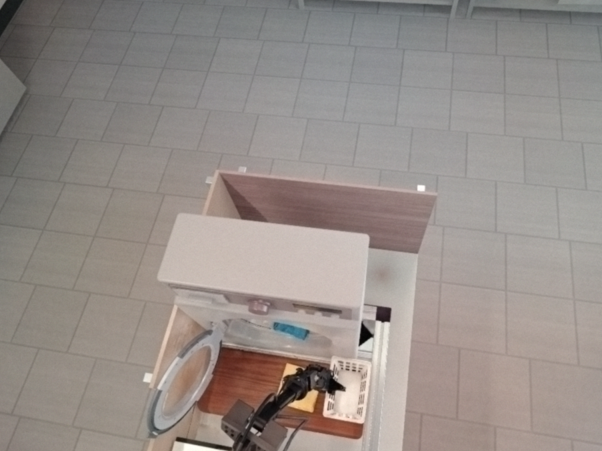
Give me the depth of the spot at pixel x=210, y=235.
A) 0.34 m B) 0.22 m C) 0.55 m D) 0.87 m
D)
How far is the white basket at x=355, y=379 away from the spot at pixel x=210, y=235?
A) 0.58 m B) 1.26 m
A)
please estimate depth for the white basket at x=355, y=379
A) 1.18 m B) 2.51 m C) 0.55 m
A)
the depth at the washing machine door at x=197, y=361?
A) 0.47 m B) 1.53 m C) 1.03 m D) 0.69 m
C)
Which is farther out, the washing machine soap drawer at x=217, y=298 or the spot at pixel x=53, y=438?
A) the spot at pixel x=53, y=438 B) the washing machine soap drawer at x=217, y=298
A)
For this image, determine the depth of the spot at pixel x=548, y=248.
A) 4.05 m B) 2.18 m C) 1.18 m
B)
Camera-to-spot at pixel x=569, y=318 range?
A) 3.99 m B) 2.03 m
B)
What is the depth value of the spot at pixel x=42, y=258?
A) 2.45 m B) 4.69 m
A)
